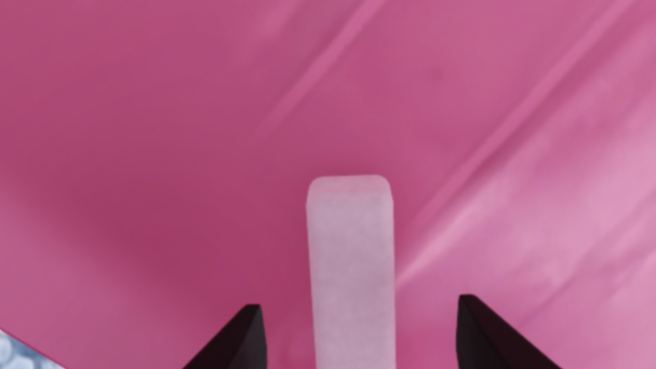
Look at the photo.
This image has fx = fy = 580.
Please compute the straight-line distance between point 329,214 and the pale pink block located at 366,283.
It's about 1.6 cm.
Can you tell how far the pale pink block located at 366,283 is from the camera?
Close to 11.5 cm.
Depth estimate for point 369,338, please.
Its depth is about 11.9 cm.
